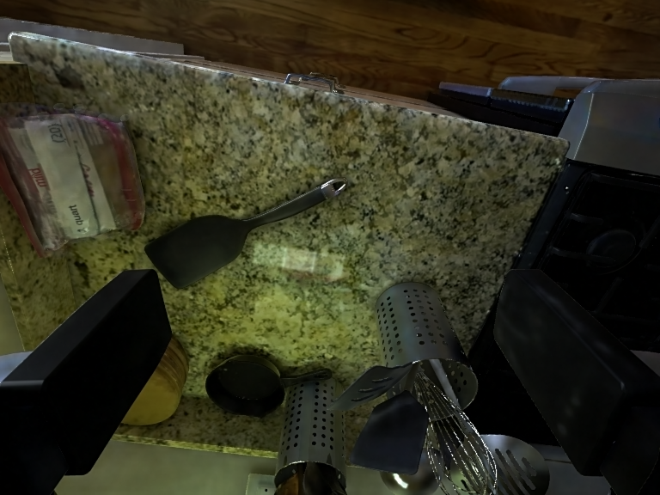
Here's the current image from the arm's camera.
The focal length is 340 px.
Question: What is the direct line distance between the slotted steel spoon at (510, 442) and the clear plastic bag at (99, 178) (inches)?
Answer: about 25.0 in

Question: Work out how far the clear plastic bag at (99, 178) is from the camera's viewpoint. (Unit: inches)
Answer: about 17.9 in

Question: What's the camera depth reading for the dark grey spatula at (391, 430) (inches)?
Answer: about 15.7 in

